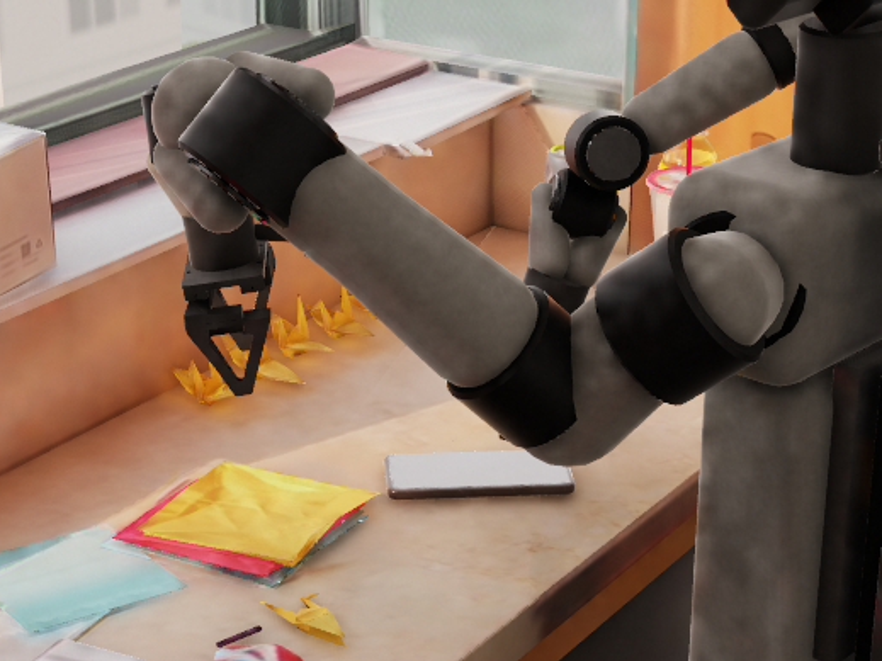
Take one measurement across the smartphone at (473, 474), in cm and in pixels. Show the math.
Physical span ≈ 17.0 cm
Opposite edges: (385, 477), (570, 471)
Span in pixels = sqrt((570 - 385)^2 + (477 - 471)^2) = 185 px
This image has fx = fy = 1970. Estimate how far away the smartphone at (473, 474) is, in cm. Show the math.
Depth = focal length * physical span / span in pixels = 1970 * 17.0 / 185 = 181.0 cm
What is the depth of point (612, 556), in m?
1.719
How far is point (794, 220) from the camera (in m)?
1.227
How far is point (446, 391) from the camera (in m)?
2.013
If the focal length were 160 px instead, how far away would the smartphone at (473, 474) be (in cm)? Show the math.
Depth = focal length * physical span / span in pixels = 160 * 17.0 / 185 = 14.7 cm
